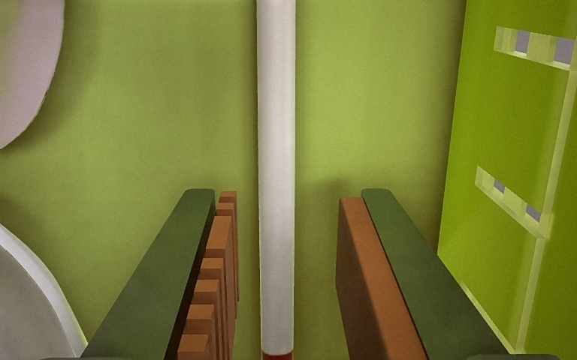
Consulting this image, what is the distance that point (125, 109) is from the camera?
0.272 ft

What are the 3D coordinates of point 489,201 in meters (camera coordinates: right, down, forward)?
(0.029, 0.003, 0.073)

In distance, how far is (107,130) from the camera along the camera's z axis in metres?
0.084

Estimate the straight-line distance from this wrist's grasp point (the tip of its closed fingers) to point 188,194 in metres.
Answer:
0.015

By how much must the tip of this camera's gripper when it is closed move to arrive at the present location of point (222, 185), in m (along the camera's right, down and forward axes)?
(-0.011, -0.008, 0.016)

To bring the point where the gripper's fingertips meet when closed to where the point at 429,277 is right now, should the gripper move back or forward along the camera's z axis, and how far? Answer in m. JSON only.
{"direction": "back", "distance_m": 0.023}

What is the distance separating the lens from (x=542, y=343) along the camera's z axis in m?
0.063

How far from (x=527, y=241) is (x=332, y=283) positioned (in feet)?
0.133

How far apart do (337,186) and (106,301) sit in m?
0.049

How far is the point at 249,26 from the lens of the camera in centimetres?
7.8

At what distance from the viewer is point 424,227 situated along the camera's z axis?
92 millimetres

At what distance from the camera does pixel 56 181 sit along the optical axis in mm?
87

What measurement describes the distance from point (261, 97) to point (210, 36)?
13 millimetres

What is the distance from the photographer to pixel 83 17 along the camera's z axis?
77 mm

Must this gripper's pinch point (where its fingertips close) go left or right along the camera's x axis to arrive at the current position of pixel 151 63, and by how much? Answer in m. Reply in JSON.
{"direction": "left", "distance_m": 0.021}

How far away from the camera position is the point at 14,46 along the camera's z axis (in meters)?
0.074

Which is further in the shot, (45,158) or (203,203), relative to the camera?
(45,158)

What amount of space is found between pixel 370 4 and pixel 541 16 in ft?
0.086

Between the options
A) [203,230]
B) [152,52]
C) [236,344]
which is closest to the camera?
[203,230]

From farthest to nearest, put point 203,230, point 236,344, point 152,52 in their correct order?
1. point 236,344
2. point 152,52
3. point 203,230

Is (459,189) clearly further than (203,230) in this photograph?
Yes

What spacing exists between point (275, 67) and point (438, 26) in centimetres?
2.7

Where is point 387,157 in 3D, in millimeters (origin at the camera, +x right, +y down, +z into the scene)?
(17, -4, 87)

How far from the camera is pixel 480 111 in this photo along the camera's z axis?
75mm

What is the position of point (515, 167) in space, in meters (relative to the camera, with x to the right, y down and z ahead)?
(0.029, -0.002, 0.066)
